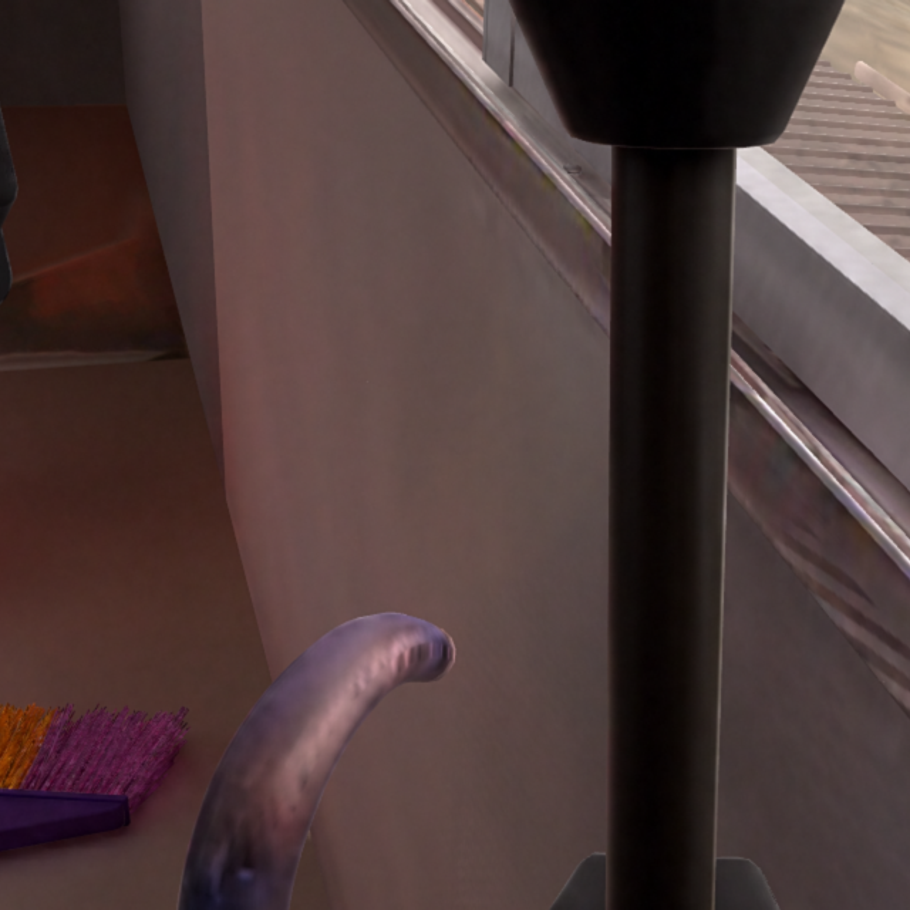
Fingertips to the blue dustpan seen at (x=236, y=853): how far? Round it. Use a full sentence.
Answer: The gap between the jaw tips and the blue dustpan is about 28cm.
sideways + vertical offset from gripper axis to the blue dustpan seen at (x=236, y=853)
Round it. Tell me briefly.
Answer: Go 11cm left and 17cm down.
